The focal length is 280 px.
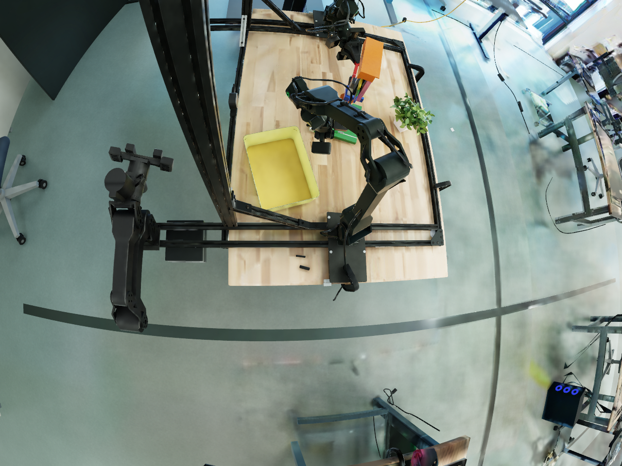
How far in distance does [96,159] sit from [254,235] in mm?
1510

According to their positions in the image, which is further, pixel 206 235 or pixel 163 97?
pixel 163 97

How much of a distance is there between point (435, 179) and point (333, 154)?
0.418m

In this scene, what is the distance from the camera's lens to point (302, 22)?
102.9cm

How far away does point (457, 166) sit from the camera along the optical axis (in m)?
2.035

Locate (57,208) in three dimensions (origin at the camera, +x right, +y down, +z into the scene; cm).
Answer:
(-171.8, -16.6, 135.0)

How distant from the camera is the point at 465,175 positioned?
204.1cm

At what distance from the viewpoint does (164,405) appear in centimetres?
131.5

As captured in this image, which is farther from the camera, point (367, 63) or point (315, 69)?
point (315, 69)

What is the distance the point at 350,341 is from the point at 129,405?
147.6cm

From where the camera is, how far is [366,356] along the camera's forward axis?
1624 millimetres

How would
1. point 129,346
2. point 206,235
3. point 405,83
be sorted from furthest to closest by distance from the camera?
point 129,346, point 405,83, point 206,235

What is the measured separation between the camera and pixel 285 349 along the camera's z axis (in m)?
1.535

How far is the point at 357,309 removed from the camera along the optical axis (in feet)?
5.462

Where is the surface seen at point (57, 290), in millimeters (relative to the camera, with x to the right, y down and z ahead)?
(-1642, 370, 1271)

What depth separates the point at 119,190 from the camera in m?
0.502

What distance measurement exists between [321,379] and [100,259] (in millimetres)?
1547
